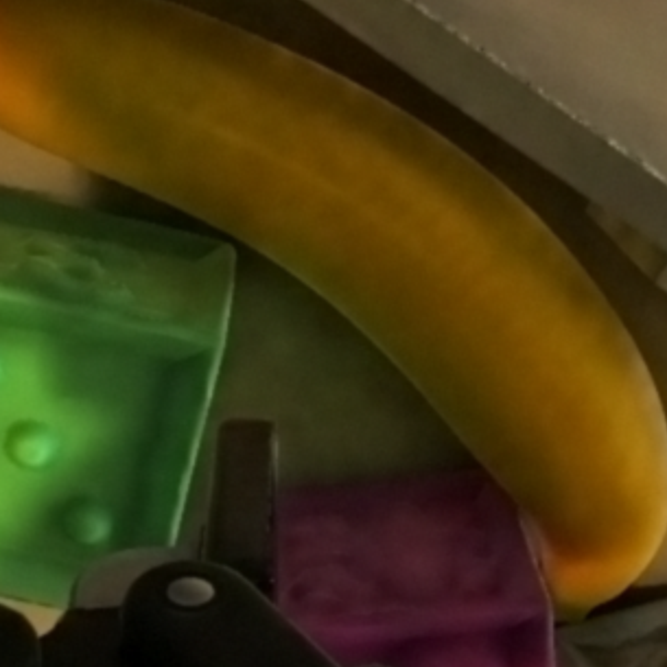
[request] Distance of point 36,110 relative to the banana at 158,86?
[reply] Roughly 2.2 centimeters
[request] What depth would a depth sensor at the camera report for the green block at 75,337?
[reply] Roughly 22.4 centimeters
[request] depth of the banana at 158,86
[reply] Roughly 22.7 centimeters
[request] Can you tell how far point 64,582 is from the camera?
[reply] Roughly 23.5 centimeters
[request] whats closer to the camera point 36,110 or point 661,615
[reply] Point 36,110
[request] I'd like to know the distance between point 55,173 and the green block at 75,337.
[reply] Roughly 5.4 centimeters
[request] please estimate depth for point 626,361
[reply] Roughly 25.4 centimeters
